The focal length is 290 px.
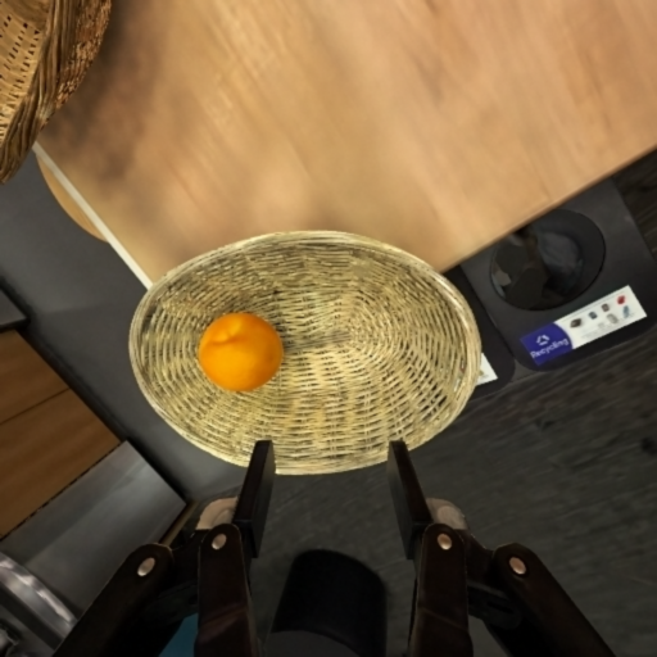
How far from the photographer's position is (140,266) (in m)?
0.245

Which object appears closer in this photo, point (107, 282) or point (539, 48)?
point (539, 48)

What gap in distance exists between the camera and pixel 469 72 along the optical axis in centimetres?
15.1

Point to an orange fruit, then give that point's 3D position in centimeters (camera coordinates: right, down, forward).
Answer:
(222, 354), at (-6.8, 1.7, 18.2)

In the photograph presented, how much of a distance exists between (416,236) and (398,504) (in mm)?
151

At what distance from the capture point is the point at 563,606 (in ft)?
0.234

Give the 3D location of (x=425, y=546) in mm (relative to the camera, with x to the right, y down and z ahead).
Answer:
(29, 65, 85)

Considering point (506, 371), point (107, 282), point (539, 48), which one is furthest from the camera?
point (107, 282)

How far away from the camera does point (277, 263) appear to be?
0.576 ft

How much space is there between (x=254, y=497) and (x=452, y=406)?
11.9 cm

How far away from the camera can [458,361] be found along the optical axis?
0.539ft

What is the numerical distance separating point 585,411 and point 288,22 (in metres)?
1.579

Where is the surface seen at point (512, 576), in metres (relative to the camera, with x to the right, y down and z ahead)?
(0.050, 0.067, 0.078)

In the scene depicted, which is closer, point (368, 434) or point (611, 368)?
point (368, 434)

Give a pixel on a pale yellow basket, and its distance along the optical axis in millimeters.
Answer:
(376, 268), 160 millimeters

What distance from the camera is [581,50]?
0.455ft

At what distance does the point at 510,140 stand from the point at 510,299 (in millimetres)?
817

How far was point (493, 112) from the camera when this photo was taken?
0.507ft

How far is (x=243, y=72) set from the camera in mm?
175
